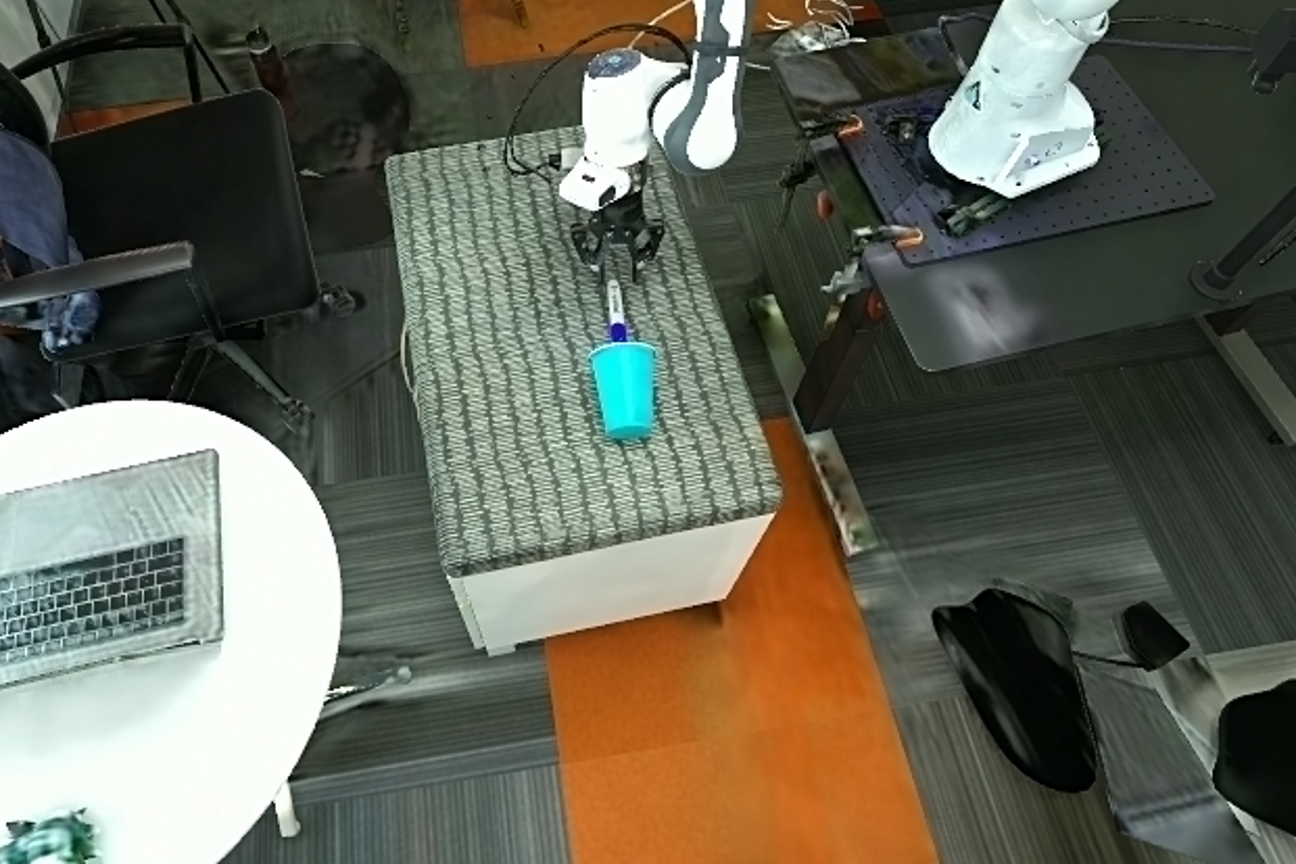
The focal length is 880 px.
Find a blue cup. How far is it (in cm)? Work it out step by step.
Location: (616, 368)
Endpoints: (622, 342), (622, 437)
Size in the image = 437 - 342 = 95 px
True size ~ 13.3 cm
Depth = focal length * true size / size in the image = 880 * 13.3 / 95 = 123.2 cm
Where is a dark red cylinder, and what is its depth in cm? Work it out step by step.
Location: (286, 97)
Endpoints: (254, 29), (290, 120)
Size in the image = sqrt((290 - 254)**2 + (120 - 29)**2) = 98 px
True size ~ 25.6 cm
Depth = focal length * true size / size in the image = 880 * 25.6 / 98 = 229.9 cm
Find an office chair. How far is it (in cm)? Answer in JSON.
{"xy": [163, 247], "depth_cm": 132.0}
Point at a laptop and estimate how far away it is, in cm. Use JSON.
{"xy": [28, 629], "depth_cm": 97.4}
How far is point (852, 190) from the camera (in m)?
1.26
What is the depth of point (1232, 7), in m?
1.44
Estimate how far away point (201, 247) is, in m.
1.53
